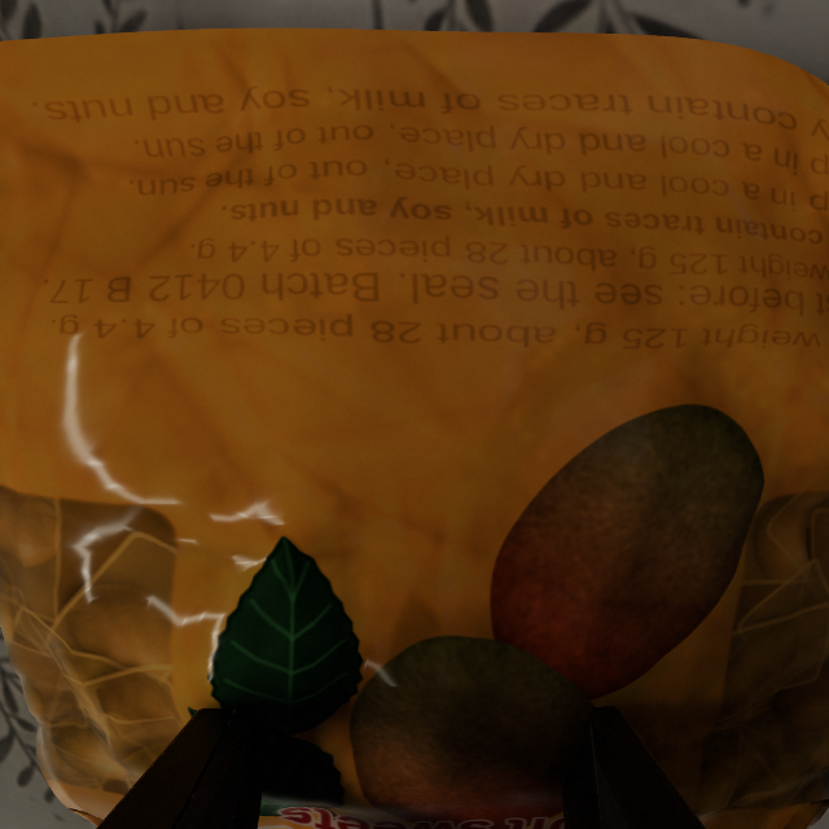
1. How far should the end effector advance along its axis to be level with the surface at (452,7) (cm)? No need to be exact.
That'd be 9 cm.
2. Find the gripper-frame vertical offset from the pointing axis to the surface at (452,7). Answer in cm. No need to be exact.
Move the gripper 9 cm up.
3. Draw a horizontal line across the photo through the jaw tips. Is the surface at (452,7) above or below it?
In the photo, the surface at (452,7) is above the jaw tips.
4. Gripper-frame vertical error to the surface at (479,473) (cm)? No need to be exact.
It's 4 cm up.
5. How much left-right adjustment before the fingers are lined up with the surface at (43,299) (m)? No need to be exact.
0.04 m to the left, roughly.
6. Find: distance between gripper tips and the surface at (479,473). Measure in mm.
The surface at (479,473) is 41 mm away.
